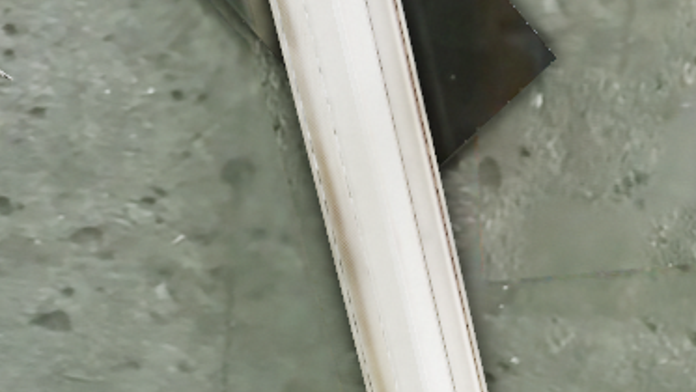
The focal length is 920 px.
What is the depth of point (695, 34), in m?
0.555
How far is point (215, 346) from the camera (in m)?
0.637
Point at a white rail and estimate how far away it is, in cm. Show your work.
Position in the image: (366, 103)
Edge pixels: (321, 204), (440, 175)
Size in the image = sqrt((440 - 321)**2 + (204 - 175)**2) = 122 px
Real size ~ 7.7 cm
Depth = focal length * real size / size in the image = 920 * 7.7 / 122 = 58.1 cm
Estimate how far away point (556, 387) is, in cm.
61.5
